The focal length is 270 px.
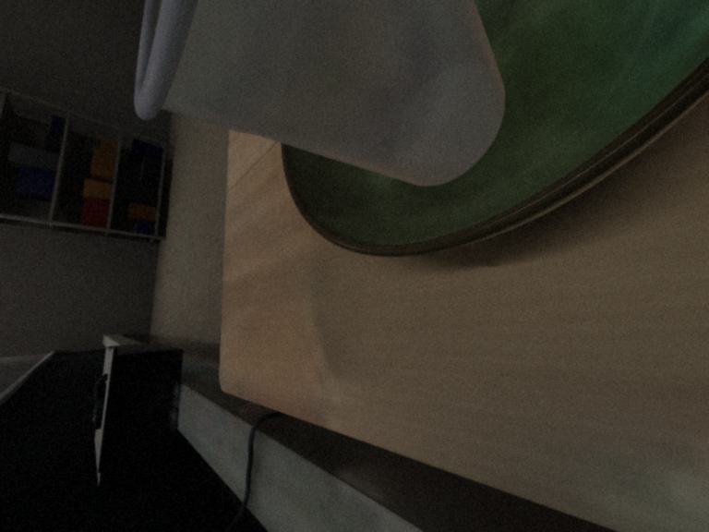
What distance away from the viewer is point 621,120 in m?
0.09

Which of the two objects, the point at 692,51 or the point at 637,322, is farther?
the point at 637,322

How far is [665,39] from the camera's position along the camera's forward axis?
89 mm

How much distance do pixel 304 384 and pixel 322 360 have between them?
0.115 ft

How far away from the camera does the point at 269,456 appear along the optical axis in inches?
12.28

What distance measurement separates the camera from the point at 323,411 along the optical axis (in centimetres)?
21.8

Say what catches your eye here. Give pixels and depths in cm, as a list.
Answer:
- black cord [248, 480]: 32.1 cm

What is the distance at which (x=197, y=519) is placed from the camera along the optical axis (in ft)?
1.36

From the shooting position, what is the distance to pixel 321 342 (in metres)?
0.23

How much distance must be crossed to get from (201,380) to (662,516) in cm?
71.3

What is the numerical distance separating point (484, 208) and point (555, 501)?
124mm

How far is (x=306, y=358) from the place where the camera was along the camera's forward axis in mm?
241

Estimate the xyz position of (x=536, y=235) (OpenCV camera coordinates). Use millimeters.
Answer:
(83, -14, 125)

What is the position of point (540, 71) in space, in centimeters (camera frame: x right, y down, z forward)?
(8.0, -8.4, 11.8)

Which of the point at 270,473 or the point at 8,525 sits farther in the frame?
the point at 8,525

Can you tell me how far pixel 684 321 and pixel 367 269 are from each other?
5.82 inches

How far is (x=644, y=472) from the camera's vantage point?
94mm

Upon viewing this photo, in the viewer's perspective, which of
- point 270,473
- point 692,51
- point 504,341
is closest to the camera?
point 692,51
